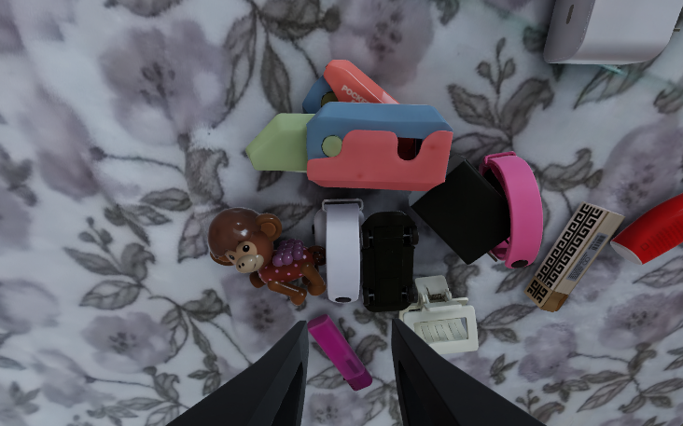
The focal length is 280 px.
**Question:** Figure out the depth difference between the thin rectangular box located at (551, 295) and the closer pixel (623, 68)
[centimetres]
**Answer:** 3.4 centimeters.

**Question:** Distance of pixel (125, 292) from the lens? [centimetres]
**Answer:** 21.7 centimeters.

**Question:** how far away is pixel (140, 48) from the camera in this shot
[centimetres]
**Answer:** 15.7 centimeters.

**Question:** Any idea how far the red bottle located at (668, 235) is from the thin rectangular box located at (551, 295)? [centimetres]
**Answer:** 8.1 centimeters.

